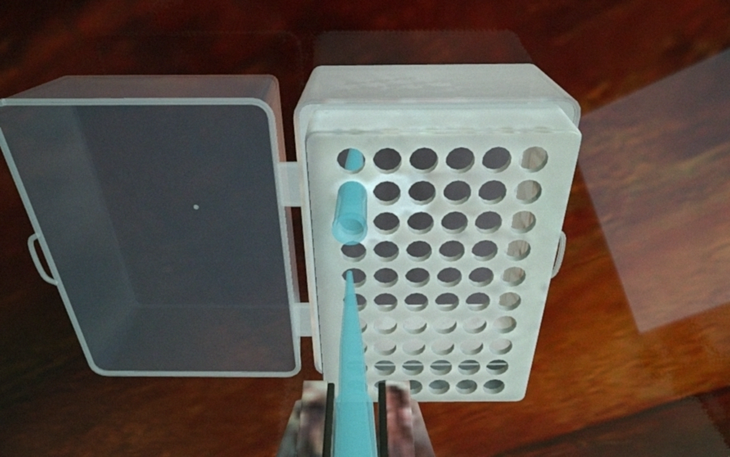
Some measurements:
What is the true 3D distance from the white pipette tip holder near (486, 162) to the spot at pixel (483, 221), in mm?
28 millimeters
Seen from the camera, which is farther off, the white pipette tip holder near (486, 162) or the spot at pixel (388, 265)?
The white pipette tip holder near (486, 162)
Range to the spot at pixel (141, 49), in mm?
197 millimeters
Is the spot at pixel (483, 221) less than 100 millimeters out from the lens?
Nope
